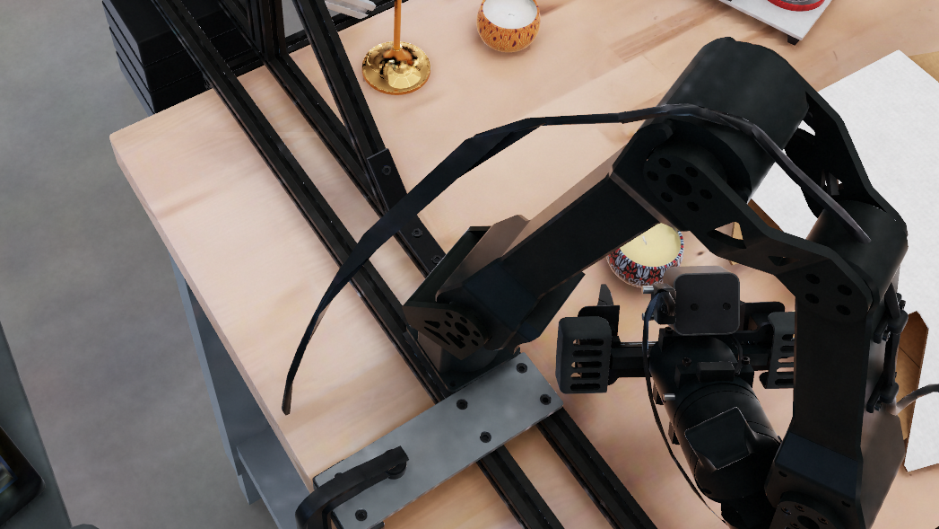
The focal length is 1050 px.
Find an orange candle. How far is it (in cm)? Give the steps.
Pixel: (519, 19)
Opposite edges: (476, 20), (540, 20)
Size in pixels = 540 - 476 = 64 px
Actual size: about 6.2 cm
Depth = focal length * actual size / size in pixels = 1050 * 6.2 / 64 = 101.7 cm
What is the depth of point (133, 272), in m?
1.842
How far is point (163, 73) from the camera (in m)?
1.098
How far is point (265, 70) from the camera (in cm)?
102.3
